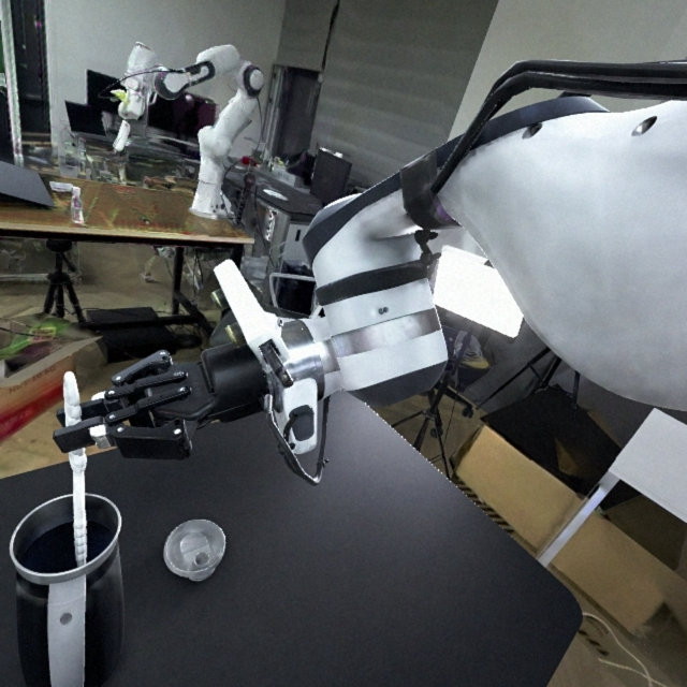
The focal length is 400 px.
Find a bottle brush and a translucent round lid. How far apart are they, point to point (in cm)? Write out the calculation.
Bottle brush: at (78, 469), depth ≈ 36.0 cm
Translucent round lid: at (198, 537), depth ≈ 61.1 cm
Difference in the image plane ≈ 18.5 cm
Depth difference = 61.1 − 36.0 = 25.1 cm
Distance = √(difference in the image plane² + depth difference²) = √(18.5² + 25.1²) = 31.2 cm
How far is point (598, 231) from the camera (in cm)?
12.6
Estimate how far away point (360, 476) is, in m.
0.83
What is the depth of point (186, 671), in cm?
47.7
